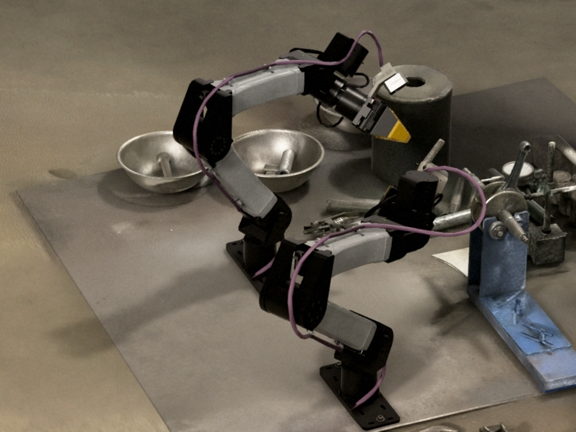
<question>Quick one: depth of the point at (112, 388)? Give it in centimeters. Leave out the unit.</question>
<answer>386</answer>
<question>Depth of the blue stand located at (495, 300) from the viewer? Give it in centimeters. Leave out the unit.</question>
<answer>404</answer>
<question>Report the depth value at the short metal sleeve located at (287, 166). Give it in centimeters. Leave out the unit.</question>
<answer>444</answer>
